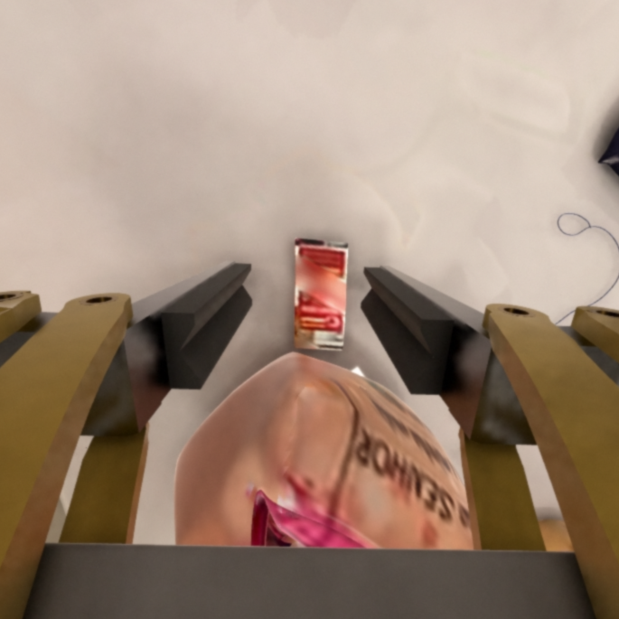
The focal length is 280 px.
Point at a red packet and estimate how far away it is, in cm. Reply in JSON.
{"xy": [320, 288], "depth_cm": 15.3}
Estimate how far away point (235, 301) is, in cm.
11.2
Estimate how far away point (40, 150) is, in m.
0.153
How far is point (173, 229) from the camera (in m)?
0.155
